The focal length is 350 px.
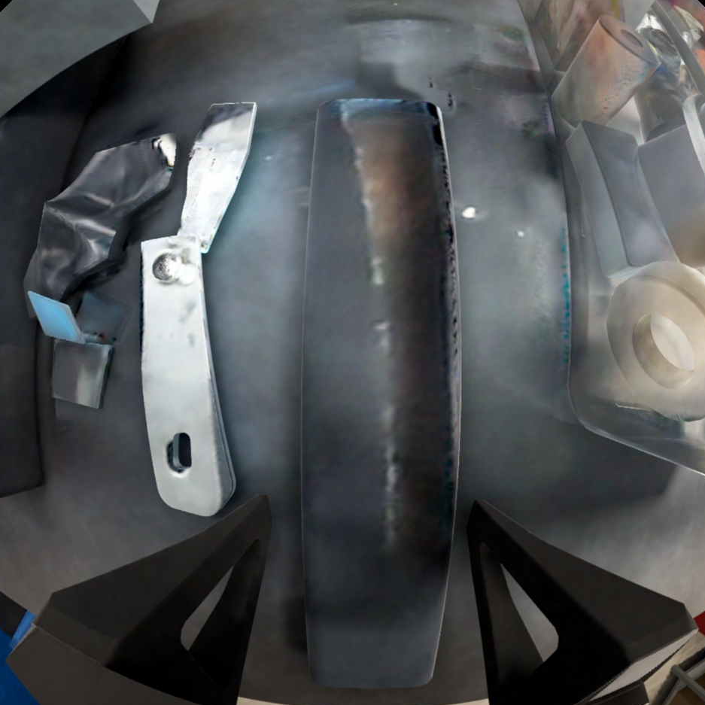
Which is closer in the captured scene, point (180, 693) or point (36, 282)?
point (180, 693)

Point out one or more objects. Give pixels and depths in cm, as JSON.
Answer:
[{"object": "long dark grey bar", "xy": [378, 567], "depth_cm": 9.3}, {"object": "small grey square", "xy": [89, 366], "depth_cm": 11.8}, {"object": "flat silver strip", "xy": [212, 153], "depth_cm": 11.6}, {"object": "torn dark wrapper", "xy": [109, 210], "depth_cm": 11.9}]

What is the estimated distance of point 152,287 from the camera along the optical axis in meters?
0.112

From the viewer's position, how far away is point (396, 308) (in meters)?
0.100

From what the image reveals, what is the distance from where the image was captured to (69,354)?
11.9 centimetres

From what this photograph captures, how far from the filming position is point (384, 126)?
0.107m

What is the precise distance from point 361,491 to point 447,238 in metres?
0.082

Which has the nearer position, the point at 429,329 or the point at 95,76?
the point at 429,329

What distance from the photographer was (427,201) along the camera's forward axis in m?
0.103

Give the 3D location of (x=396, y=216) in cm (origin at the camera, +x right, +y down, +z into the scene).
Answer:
(1.4, -4.3, 10.3)

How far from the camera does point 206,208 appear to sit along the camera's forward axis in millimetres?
116

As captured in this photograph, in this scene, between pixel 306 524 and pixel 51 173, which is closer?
pixel 306 524

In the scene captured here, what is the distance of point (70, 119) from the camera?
0.123m

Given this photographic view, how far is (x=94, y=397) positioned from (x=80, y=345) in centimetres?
2.4

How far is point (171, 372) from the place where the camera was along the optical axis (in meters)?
0.109

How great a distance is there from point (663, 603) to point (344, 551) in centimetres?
8.7

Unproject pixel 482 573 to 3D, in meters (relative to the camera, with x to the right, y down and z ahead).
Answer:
(0.039, 0.065, 0.082)

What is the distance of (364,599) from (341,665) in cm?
3.5
